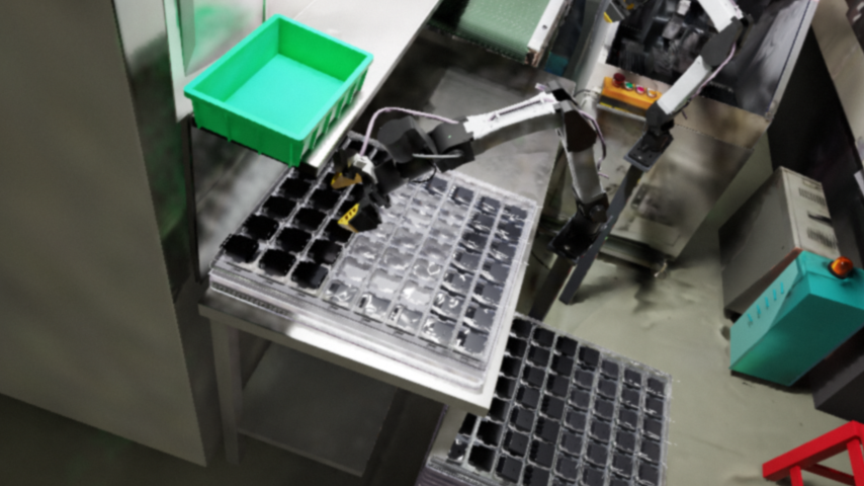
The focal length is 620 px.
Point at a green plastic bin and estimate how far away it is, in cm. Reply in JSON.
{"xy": [324, 72], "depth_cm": 102.9}
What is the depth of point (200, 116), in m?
0.863
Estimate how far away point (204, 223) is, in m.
1.076
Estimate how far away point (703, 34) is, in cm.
201.3
